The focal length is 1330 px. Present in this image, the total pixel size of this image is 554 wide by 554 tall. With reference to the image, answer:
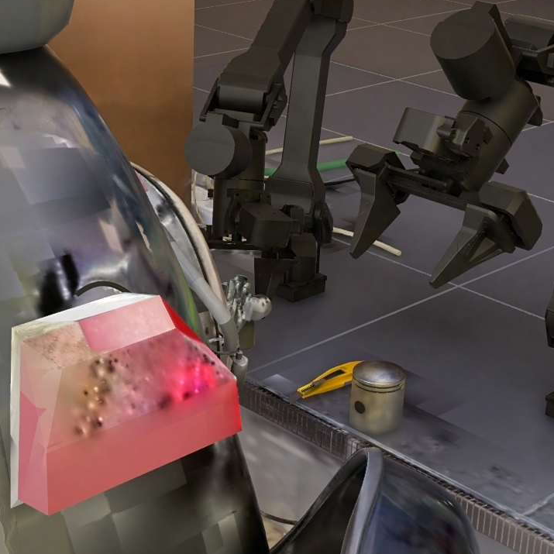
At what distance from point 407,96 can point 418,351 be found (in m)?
1.224

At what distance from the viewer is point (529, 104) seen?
1.183 m

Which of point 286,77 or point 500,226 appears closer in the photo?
point 500,226

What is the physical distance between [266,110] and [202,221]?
47.5cm

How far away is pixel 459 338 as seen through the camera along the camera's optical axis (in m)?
1.685

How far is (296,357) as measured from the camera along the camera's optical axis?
1.618 metres

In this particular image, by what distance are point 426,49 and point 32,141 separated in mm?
2342

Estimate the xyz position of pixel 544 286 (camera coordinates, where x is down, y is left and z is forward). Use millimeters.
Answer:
(13, -373, 1856)

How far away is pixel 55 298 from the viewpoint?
0.900 meters

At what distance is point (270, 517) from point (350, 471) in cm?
12.4

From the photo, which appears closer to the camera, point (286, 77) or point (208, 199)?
point (208, 199)

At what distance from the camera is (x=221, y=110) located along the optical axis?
146.8 cm

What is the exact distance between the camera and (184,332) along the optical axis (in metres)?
0.892

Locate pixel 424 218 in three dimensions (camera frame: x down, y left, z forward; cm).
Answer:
(-9.1, -23.1, 209.0)

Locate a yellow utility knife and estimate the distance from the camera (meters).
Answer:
(345, 376), 1.544 meters

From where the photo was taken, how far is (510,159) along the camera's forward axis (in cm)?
239.9

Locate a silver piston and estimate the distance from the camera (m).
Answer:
(367,397), 1.436 m

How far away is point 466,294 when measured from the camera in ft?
5.971

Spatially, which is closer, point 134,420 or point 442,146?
point 134,420
